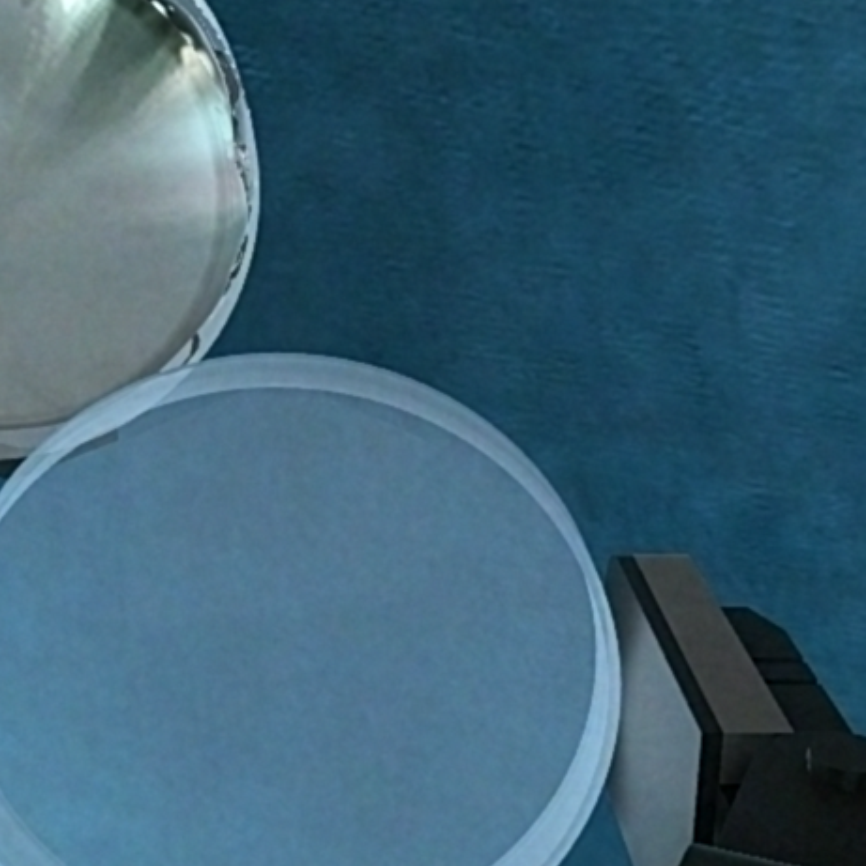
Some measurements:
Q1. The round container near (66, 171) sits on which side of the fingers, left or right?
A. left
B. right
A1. A.

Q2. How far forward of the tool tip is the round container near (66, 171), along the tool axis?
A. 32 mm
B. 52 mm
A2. A.

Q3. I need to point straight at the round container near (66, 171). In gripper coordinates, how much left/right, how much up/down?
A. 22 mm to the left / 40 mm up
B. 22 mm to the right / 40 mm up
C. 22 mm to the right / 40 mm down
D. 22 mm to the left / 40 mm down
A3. A.

